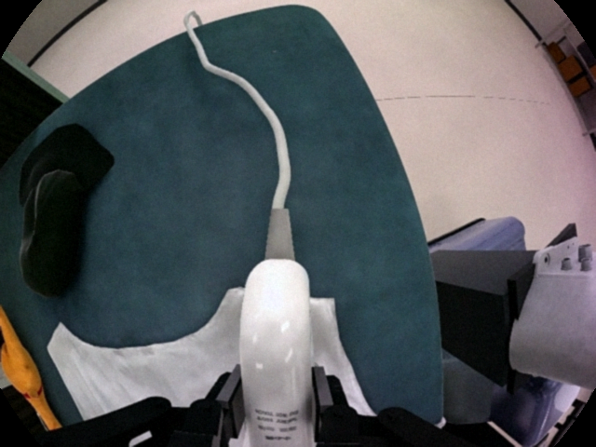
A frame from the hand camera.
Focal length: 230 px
the white power cord near (285, 174) depth value (cm): 12.5
camera depth of the white handheld appliance near (281, 342) (cm): 7.4
spatial distance pixel (339, 51) to the white power cord near (285, 174) (cm): 17.3
dist the white handheld appliance near (281, 342) to pixel (272, 34) (cm): 27.4
camera depth of pixel (161, 47) (cm): 19.4
